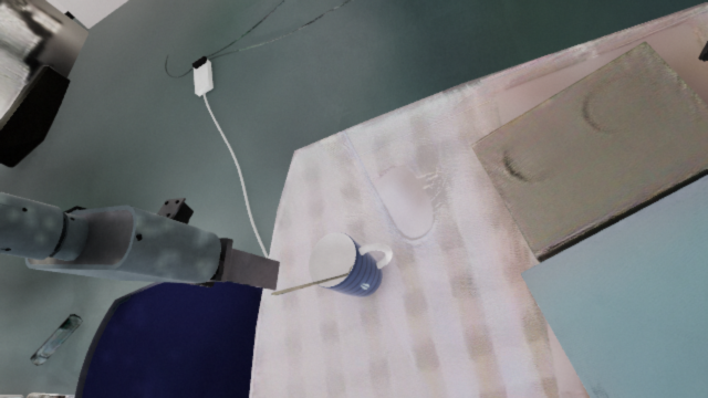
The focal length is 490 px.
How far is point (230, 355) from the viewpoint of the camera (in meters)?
1.00

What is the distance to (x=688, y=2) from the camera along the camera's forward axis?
145.0 cm

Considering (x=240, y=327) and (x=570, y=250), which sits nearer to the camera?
(x=570, y=250)

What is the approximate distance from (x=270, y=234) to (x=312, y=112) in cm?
58.4

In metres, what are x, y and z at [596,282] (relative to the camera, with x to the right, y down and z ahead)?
(0.251, 0.086, 0.505)

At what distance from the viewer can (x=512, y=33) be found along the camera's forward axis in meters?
1.75

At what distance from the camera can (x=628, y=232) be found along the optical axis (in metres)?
0.51

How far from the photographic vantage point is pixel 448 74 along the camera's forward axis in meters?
1.84

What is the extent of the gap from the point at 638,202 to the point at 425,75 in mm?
1460

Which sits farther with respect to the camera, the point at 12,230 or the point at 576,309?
the point at 576,309

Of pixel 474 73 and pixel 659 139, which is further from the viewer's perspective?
pixel 474 73

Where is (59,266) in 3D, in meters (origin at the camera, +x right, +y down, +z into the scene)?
(-0.236, 0.054, 0.391)

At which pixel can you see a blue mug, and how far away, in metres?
(335, 245), 0.705 metres

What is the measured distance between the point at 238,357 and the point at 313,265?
444 millimetres

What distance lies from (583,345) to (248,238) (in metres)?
1.71

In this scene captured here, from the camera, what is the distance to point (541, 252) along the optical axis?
556 millimetres

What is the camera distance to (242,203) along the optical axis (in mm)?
2176

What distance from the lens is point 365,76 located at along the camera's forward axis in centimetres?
208.3
